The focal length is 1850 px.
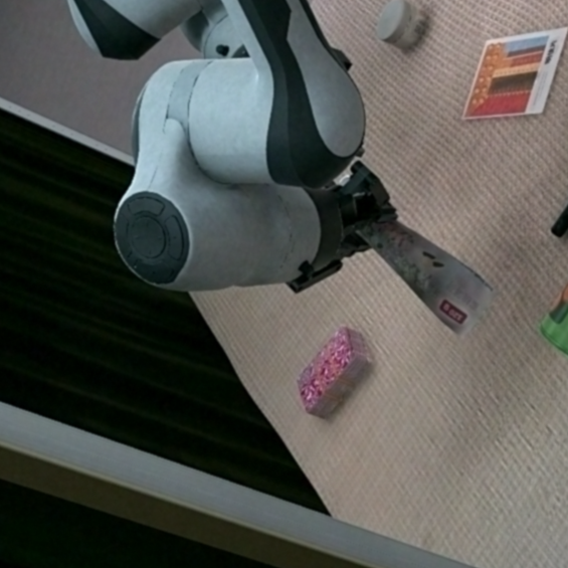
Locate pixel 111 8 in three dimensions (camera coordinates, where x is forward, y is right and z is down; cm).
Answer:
(180.5, -16.9, -26.9)

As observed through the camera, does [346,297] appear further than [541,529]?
Yes

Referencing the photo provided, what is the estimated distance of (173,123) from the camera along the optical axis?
4.569ft

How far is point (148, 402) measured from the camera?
2.434m

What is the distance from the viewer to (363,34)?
7.267 ft

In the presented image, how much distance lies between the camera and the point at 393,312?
1.934 metres

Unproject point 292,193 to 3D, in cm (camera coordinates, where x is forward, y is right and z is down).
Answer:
(148.7, 0.6, -7.3)

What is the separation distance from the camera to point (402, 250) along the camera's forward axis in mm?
1635

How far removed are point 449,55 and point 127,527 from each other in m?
0.981

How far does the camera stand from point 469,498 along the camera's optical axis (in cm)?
170.5

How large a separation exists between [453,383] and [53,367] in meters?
0.738

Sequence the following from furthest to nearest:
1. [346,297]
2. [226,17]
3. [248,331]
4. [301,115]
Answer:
1. [248,331]
2. [346,297]
3. [226,17]
4. [301,115]

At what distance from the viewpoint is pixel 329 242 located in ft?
5.014

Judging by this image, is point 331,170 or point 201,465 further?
point 201,465

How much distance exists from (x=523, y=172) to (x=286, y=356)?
1.351 feet

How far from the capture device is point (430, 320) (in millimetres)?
1867

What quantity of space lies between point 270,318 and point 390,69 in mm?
320
